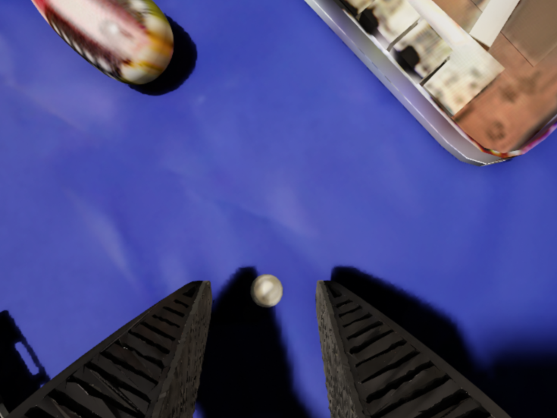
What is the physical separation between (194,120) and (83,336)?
0.088 meters

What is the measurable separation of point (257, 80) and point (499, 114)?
0.088m

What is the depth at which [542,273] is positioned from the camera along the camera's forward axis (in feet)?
0.404

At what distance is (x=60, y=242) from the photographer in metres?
0.121

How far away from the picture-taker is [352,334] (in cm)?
7.1

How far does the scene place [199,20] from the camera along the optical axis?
0.130m

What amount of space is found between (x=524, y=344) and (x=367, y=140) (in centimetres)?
9.2

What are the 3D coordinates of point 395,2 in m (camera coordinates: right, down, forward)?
(0.039, -0.069, 0.113)

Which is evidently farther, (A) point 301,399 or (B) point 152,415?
(A) point 301,399

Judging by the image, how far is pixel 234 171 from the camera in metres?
0.125

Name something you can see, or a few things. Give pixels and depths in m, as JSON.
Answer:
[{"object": "small off-white disc", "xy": [260, 287], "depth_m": 0.118}]

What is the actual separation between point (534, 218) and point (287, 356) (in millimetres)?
103

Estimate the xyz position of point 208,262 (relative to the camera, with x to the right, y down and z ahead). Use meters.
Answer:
(-0.026, 0.020, 0.121)

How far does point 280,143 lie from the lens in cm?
12.6

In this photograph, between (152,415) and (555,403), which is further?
(555,403)

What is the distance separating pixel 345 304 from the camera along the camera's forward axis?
80 mm

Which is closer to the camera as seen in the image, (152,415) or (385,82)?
(152,415)

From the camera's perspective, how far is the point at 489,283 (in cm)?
12.2
